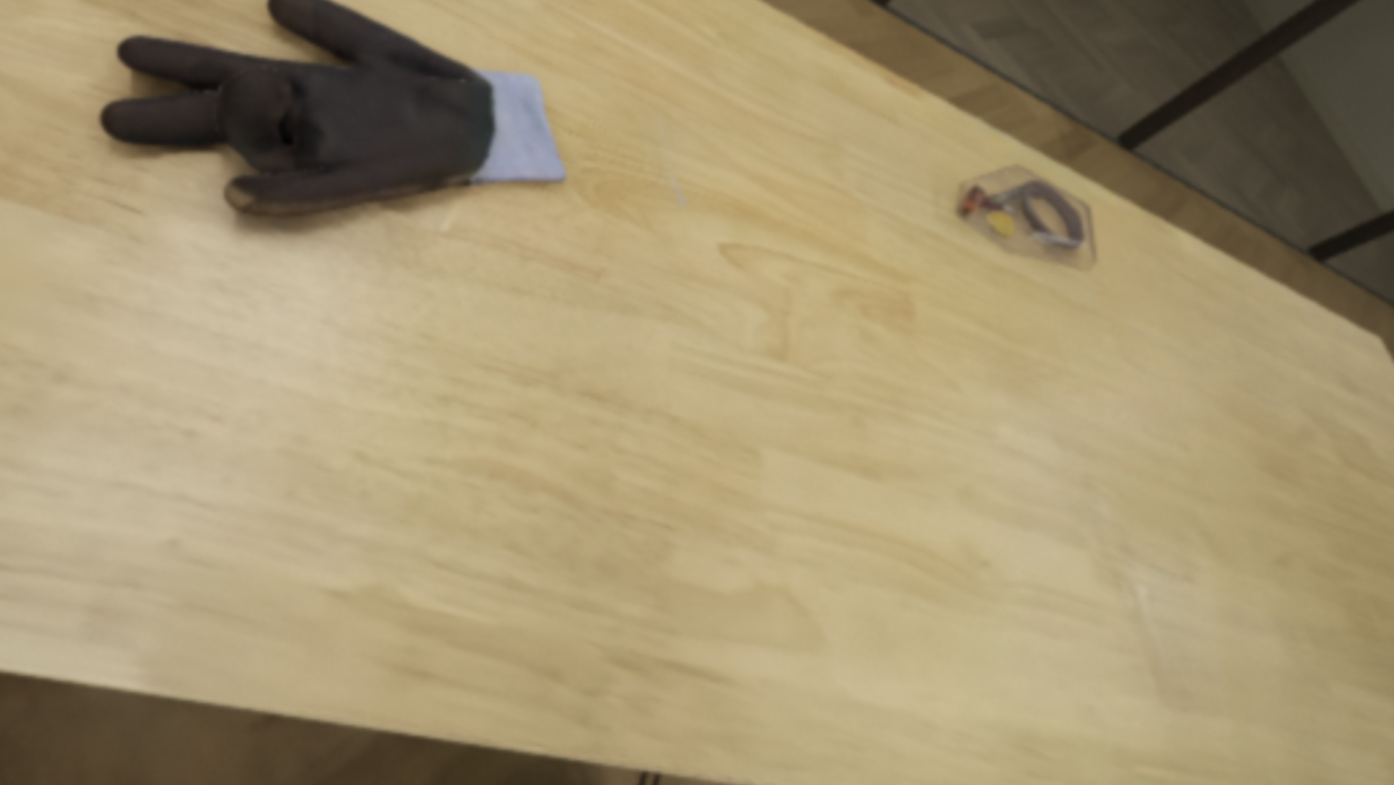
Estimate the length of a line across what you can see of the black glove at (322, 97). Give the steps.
Actual size ≈ 18.1 cm
Edge pixels: (101, 127), (510, 73)
Size in the image = √((510 - 101)² + (127 - 73)²) = 413 px
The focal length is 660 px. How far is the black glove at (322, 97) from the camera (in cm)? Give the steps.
Distance from the camera = focal length × actual size / size in the image = 660 × 18.1 / 413 = 28.9 cm
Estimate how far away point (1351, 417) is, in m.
0.627
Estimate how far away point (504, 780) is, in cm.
78.4
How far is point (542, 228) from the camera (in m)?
0.329
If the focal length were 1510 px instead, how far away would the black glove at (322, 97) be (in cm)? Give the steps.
Distance from the camera = focal length × actual size / size in the image = 1510 × 18.1 / 413 = 66.2 cm
